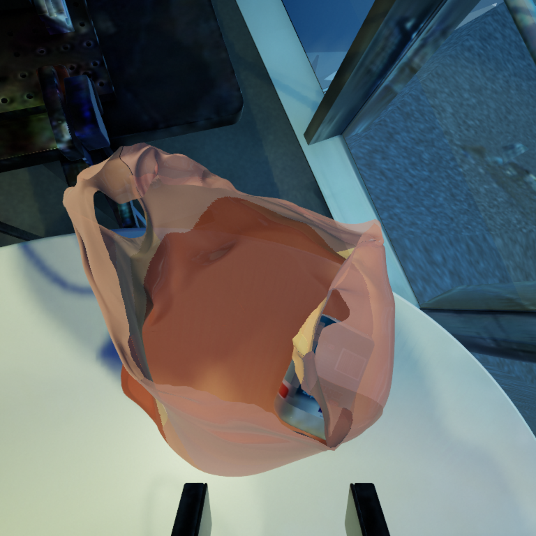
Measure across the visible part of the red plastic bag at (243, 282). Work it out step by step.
Actual span ~ 21.4 cm
Opposite edges: (207, 169), (300, 459)
Span in the image = sqrt((300 - 207)**2 + (459 - 169)**2) = 305 px
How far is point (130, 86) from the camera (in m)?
0.370
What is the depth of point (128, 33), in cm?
37.6
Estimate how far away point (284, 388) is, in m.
0.258
